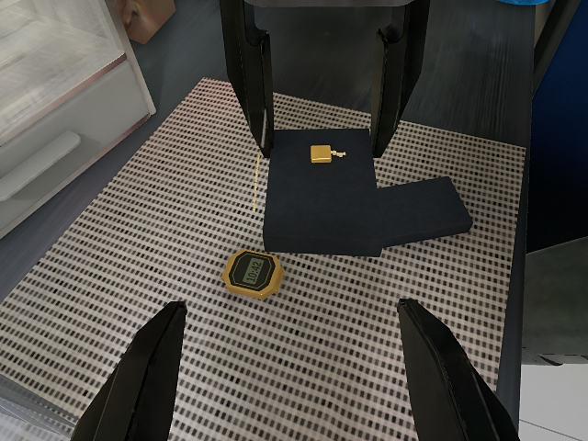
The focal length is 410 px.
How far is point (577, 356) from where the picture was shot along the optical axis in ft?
1.169

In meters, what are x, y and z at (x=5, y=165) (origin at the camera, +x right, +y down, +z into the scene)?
(-0.202, -0.038, 0.288)

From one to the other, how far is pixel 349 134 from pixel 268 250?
0.224 ft

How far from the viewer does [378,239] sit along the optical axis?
0.157 m

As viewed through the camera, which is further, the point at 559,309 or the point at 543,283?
the point at 543,283

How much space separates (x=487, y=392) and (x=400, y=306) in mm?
36

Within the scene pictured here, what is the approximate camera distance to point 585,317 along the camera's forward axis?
0.317m

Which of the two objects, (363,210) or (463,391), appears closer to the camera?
(463,391)

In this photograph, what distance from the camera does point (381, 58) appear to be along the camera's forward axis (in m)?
0.159

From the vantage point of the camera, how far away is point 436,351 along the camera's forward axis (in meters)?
0.103

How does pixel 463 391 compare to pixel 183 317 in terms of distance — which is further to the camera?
pixel 183 317

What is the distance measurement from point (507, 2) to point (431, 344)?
0.527m

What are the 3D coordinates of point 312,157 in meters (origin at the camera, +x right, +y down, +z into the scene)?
(0.008, -0.028, 0.180)

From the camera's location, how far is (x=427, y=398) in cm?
10.6

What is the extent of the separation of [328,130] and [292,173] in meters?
0.032

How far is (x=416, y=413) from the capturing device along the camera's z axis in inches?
4.49

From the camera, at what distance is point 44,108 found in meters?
0.298
